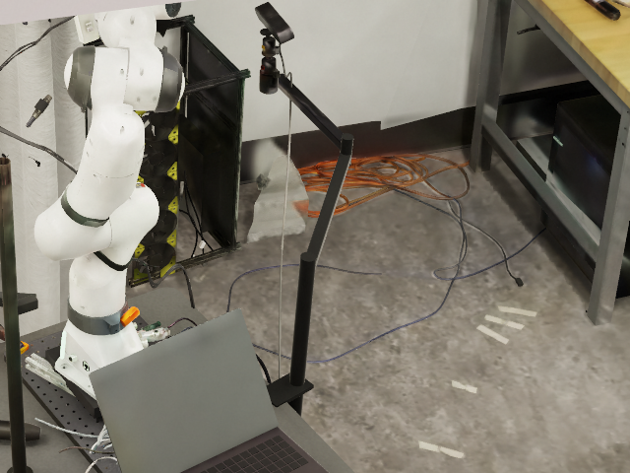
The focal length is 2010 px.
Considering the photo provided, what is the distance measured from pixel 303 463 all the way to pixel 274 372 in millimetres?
1828

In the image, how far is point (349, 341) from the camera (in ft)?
18.65

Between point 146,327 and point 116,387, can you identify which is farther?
point 146,327

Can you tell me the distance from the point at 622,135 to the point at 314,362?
105.4 cm

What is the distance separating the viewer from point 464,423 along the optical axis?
17.844 feet

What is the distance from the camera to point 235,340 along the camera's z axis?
376.4 cm

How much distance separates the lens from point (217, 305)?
576.9cm

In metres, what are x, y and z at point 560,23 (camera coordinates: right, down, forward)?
(0.696, -0.604, 5.682)

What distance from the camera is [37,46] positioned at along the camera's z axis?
13.852ft

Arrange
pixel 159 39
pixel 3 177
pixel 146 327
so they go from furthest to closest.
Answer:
pixel 159 39 → pixel 146 327 → pixel 3 177

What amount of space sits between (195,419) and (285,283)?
7.164 feet

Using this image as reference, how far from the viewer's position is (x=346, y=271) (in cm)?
593.9

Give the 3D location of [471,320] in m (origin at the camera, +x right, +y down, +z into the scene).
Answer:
(0.451, 0.243, 5.800)

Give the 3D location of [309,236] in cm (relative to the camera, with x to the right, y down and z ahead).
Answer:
(-1.6, -0.1, 607.4)

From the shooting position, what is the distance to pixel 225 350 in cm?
375.2

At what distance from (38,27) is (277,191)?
6.428 feet

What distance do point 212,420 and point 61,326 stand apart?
626 millimetres

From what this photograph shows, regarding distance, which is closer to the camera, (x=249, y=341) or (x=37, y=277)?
(x=249, y=341)

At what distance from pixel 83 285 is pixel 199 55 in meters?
1.98

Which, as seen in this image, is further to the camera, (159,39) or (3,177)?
(159,39)

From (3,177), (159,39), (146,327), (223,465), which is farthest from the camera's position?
(159,39)

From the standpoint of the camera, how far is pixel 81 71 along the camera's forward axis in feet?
11.90

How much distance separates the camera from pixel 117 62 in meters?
3.64
